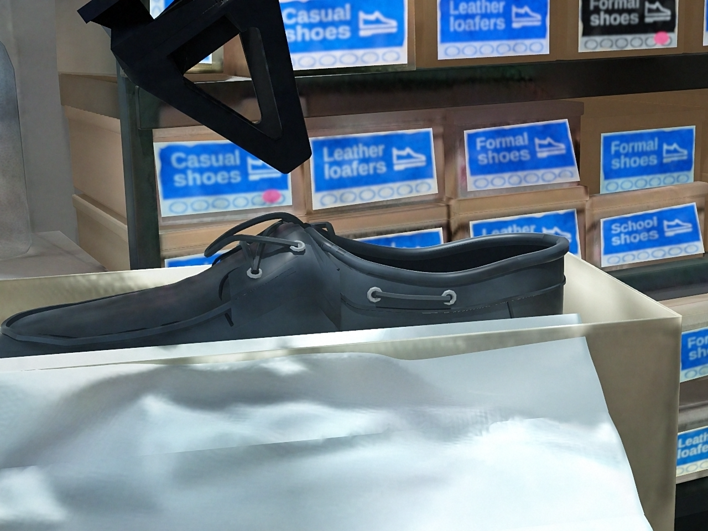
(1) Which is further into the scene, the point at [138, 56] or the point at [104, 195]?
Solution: The point at [104, 195]
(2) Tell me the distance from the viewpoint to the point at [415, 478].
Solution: Approx. 400 mm
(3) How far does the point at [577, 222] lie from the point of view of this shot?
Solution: Approx. 1166 mm
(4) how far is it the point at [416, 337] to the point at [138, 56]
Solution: Approx. 154 mm
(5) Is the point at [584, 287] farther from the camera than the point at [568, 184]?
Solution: Nope
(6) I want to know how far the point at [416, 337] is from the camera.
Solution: Approx. 444 mm
